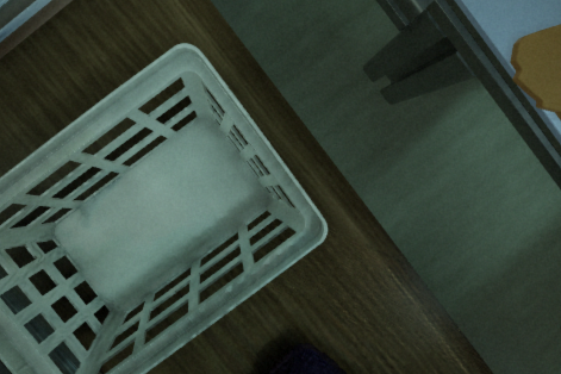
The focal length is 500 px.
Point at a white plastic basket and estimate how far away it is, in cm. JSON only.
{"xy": [138, 226], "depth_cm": 27.3}
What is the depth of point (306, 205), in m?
0.222
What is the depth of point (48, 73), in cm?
26.7
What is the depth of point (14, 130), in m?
0.268
